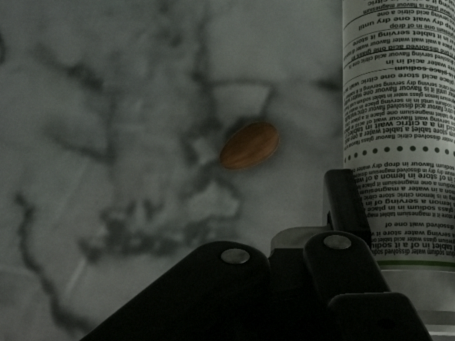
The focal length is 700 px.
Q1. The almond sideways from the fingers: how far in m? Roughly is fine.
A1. Approximately 0.04 m left.

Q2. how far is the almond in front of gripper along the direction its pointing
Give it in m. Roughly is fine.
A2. About 0.05 m along the axis.

